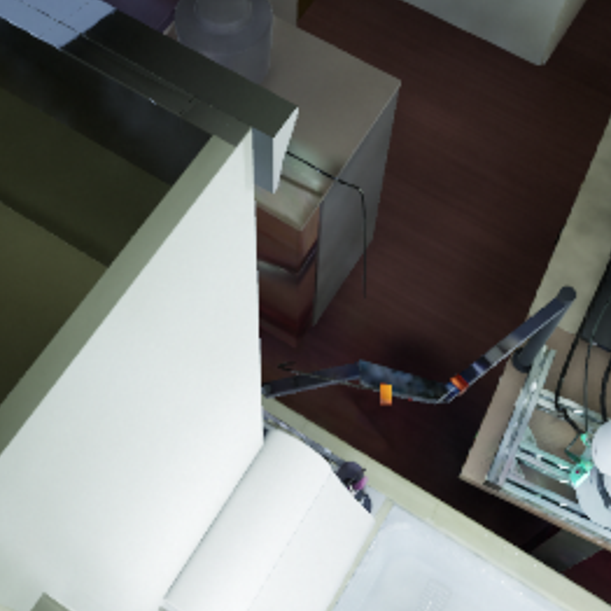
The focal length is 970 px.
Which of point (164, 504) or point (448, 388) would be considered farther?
point (448, 388)

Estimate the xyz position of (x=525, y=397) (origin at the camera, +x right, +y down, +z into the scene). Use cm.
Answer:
(49.2, 20.5, 219.9)

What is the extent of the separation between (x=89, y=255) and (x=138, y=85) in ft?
1.47

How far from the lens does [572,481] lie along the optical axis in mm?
2113

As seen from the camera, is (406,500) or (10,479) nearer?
(10,479)

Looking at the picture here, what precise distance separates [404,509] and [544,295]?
634 mm

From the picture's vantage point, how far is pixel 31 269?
100.6 centimetres

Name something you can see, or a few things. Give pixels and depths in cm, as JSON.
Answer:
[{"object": "white roll", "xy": [255, 551], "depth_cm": 130.4}]

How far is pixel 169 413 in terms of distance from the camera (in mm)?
824

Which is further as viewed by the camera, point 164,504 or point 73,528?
point 164,504

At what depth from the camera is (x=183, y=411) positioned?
86.4 cm

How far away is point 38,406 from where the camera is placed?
0.55 meters

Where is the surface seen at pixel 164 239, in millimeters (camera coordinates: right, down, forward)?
(-87, -41, 596)

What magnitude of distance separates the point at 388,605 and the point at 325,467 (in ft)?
3.02

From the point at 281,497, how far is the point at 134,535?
403 millimetres

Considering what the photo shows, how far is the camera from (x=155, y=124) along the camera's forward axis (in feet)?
2.17

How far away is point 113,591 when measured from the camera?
99.8 cm

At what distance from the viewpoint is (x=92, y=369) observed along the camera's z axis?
1.969 feet
